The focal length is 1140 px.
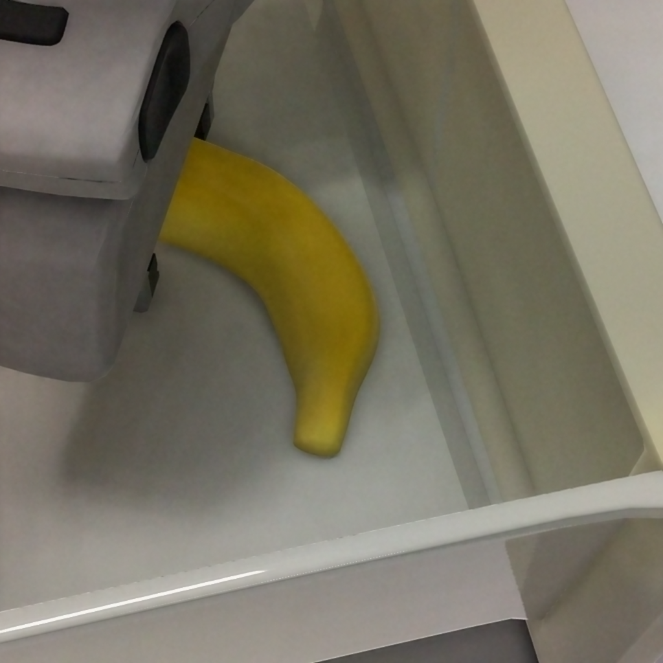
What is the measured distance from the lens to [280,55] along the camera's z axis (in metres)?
0.47

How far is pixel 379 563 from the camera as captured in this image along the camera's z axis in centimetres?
22.8

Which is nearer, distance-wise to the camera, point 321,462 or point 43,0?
point 43,0

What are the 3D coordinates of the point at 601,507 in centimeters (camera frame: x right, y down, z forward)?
(5.5, 3.6, 23.2)

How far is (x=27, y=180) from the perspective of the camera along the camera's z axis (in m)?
0.26

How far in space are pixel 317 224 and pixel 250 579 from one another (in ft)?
0.64

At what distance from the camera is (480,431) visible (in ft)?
1.31

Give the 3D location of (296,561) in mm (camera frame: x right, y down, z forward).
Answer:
(-7, 45, 225)

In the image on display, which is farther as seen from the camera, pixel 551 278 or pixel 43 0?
pixel 551 278

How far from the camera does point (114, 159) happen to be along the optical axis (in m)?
0.26

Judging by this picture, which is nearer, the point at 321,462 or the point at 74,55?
the point at 74,55

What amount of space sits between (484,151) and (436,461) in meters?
0.10

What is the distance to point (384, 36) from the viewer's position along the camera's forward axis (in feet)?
1.53

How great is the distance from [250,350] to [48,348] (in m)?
0.10

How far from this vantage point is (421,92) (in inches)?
16.92

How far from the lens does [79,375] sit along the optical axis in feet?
1.05
